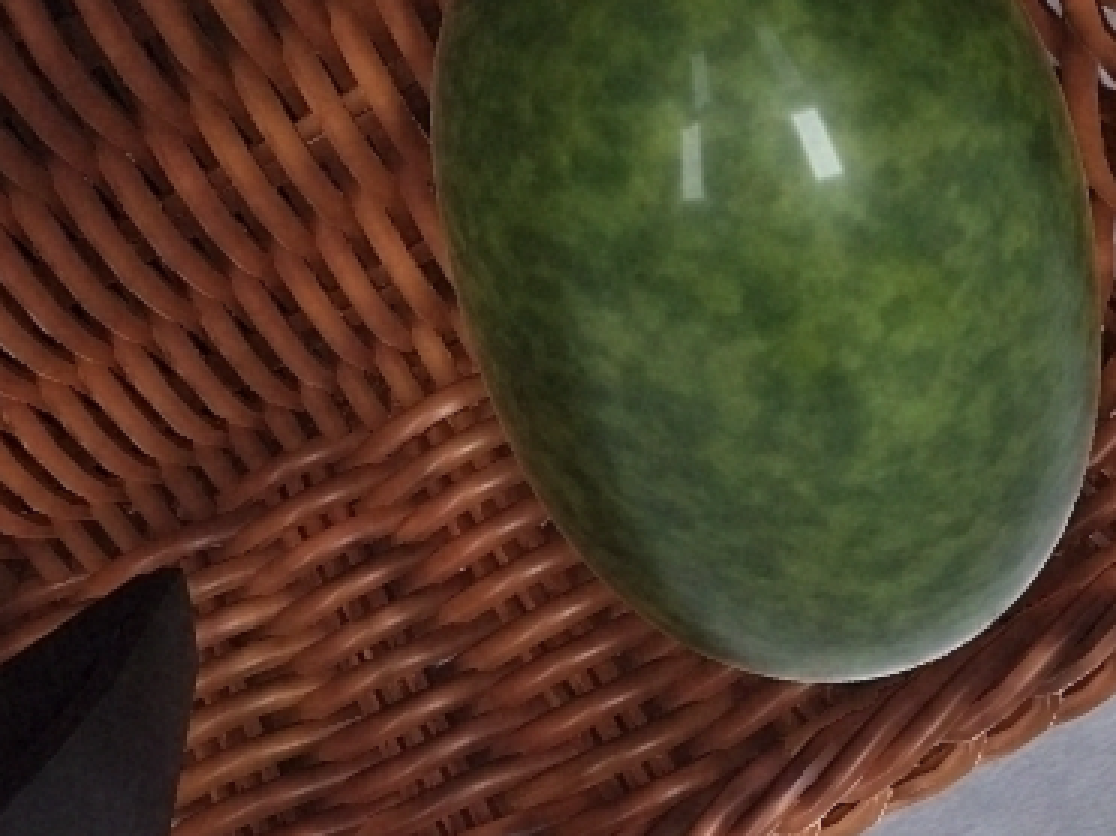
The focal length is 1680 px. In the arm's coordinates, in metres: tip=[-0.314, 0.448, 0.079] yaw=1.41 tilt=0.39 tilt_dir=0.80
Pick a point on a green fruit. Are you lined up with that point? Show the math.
Green fruit: at (834, 139)
Going straight down, the gripper lands at: (640, 321)
Error right in the image ≈ 0.015 m
Error up in the image ≈ 0.015 m
Image right, in the arm's axes = (cos(yaw), sin(yaw)) = (cos(1.41), sin(1.41)) = (0.160, 0.987)
Image up, in the arm's axes = (-sin(yaw), cos(yaw)) = (-0.987, 0.160)
Move = error right · image right + error up · image up = 0.015 · (0.160, 0.987) + 0.015 · (-0.987, 0.160) = (-0.012, 0.017) m
Target = tip + move = (-0.314, 0.448) + (-0.012, 0.017) = (-0.326, 0.465) m
Length of the move = √((-0.012)² + 0.017²) = 0.021 m
Lined up (within 0.02 m)? 0.021 ≥ 0.02, so no
